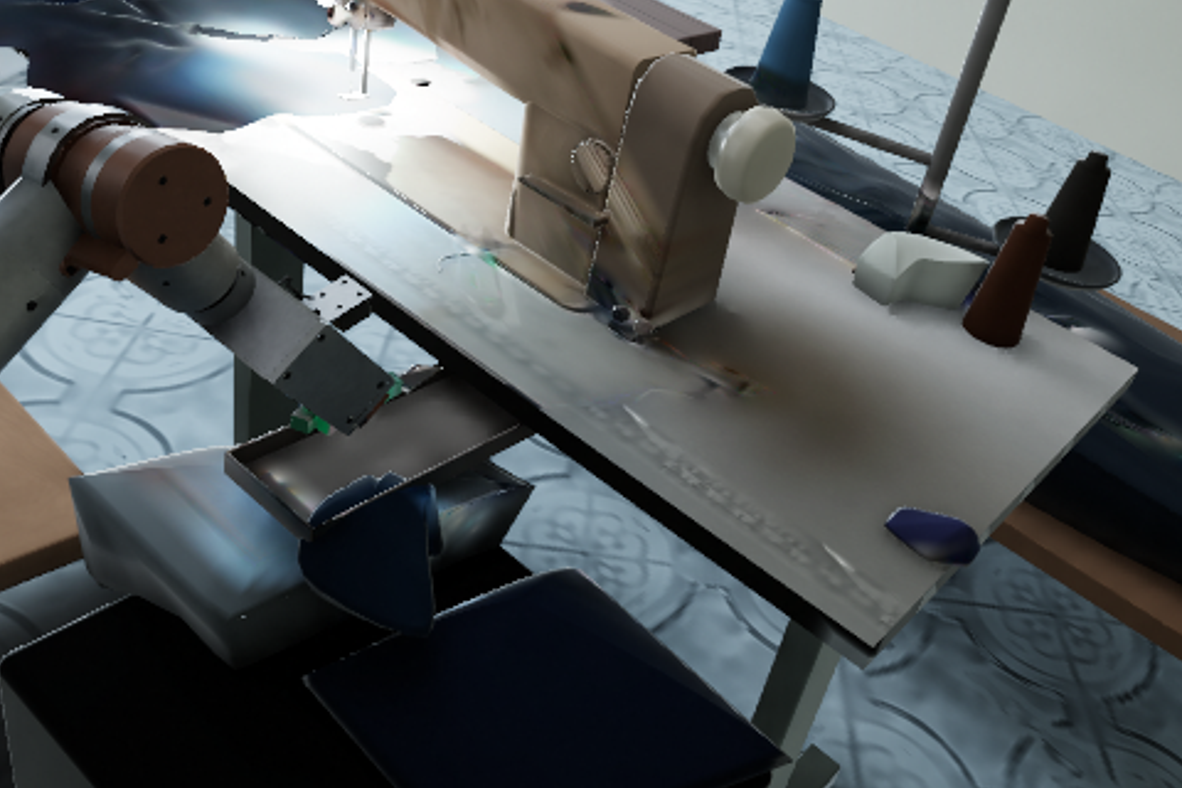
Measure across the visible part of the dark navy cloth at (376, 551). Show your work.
Actual span ≈ 8.1 cm
Edges: (298, 542), (427, 557)
Span in the image = √((427 − 298)² + (557 − 542)²) = 130 px
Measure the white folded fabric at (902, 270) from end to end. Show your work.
Actual span ≈ 11.8 cm
Edges: (857, 259), (972, 288)
Span in the image = √((972 − 857)² + (288 − 259)²) = 119 px
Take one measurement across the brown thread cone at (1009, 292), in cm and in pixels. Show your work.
Actual span ≈ 13.3 cm
Edges: (985, 342), (1047, 217)
Span in the image = √((1047 − 985)² + (342 − 217)²) = 140 px
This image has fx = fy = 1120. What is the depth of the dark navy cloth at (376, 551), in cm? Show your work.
Depth = focal length × actual span ÷ span in the image = 1120 × 8.1 ÷ 130 = 69.8 cm
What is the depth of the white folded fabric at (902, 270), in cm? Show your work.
Depth = focal length × actual span ÷ span in the image = 1120 × 11.8 ÷ 119 = 111.1 cm
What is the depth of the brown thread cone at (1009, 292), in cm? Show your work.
Depth = focal length × actual span ÷ span in the image = 1120 × 13.3 ÷ 140 = 106.4 cm
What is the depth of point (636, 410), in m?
0.854
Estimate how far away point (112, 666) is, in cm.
70.6
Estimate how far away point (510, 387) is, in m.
0.839
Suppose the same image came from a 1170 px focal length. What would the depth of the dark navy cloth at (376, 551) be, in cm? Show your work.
Depth = focal length × actual span ÷ span in the image = 1170 × 8.1 ÷ 130 = 72.9 cm
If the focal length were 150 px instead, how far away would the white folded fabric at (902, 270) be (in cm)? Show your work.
Depth = focal length × actual span ÷ span in the image = 150 × 11.8 ÷ 119 = 14.9 cm
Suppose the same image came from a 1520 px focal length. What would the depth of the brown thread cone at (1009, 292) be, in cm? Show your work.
Depth = focal length × actual span ÷ span in the image = 1520 × 13.3 ÷ 140 = 144.4 cm
